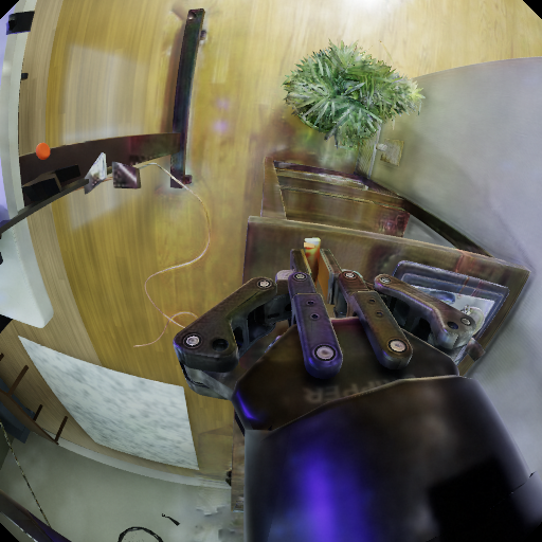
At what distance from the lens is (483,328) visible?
0.684 ft

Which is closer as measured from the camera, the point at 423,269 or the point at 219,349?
the point at 219,349

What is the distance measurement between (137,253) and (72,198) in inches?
16.37

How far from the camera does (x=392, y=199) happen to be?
51.2cm

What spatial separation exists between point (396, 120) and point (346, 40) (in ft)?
1.300

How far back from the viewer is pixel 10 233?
160 millimetres

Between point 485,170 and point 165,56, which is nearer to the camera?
point 485,170

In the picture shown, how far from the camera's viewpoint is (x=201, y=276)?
3.553ft

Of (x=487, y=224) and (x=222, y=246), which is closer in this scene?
(x=487, y=224)

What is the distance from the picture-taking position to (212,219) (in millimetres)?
953

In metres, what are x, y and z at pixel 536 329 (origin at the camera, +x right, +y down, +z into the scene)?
(0.327, 0.072, 0.185)

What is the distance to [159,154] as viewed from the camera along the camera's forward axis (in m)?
0.591

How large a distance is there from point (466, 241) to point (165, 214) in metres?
0.969

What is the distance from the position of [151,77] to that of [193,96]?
188 mm

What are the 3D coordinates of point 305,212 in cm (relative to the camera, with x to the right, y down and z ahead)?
(7.1, -12.1, 51.4)

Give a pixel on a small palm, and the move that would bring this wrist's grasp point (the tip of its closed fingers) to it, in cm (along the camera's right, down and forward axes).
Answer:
[319,91], offset (6.7, -34.0, 22.8)

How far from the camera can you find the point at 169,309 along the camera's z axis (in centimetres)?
117.6

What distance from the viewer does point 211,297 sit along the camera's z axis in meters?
1.141
